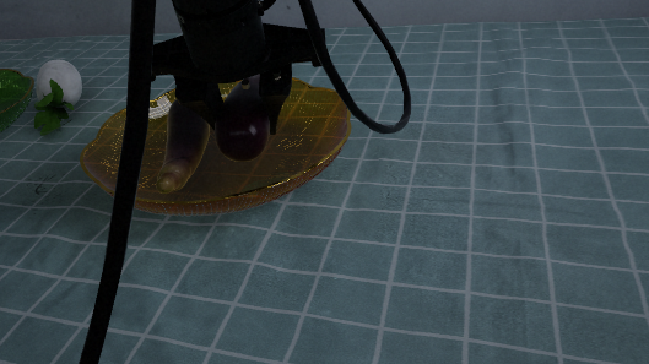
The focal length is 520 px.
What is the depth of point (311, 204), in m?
0.429
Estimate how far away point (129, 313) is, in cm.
35.3
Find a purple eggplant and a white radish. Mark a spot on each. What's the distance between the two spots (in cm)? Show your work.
Purple eggplant: pixel (179, 152), depth ≈ 45.9 cm
White radish: pixel (61, 97), depth ≈ 63.3 cm
Offset in the image plane ≈ 19.0 cm
Depth offset = 63.3 - 45.9 = 17.4 cm
Total distance = sqrt(offset in the image plane^2 + depth offset^2) = sqrt(19.0^2 + 17.4^2) = 25.8 cm
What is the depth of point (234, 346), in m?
0.319
